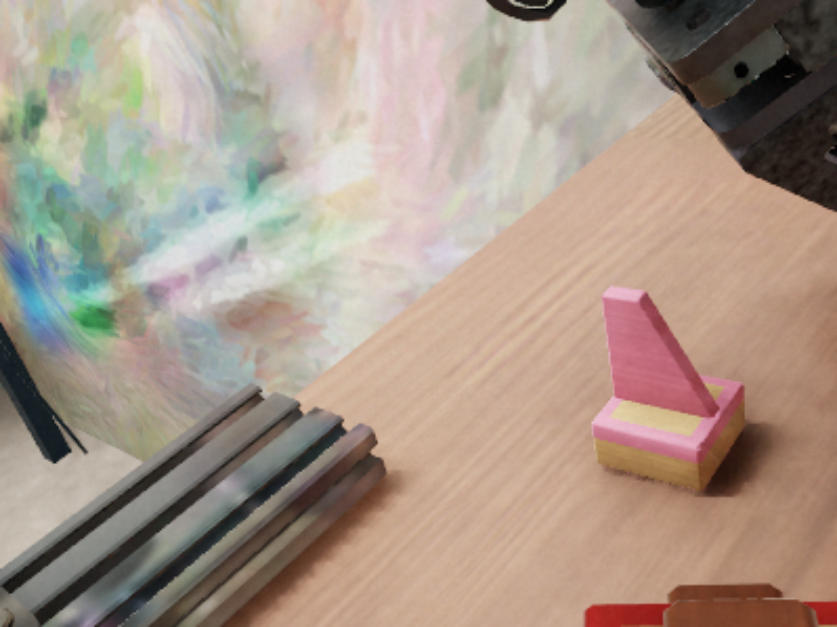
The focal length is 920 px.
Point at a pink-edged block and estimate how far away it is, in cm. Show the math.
Location: (649, 418)
Edges: (612, 384), (744, 395)
Span in pixels = √((744 - 612)² + (395 - 384)²) = 132 px
Real span ≈ 3.5 cm
Distance from the camera = focal length · real span / span in pixels = 920 · 3.5 / 132 = 24.4 cm
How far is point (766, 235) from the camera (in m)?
0.35
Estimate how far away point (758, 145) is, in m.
0.20
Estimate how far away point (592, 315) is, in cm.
33.2
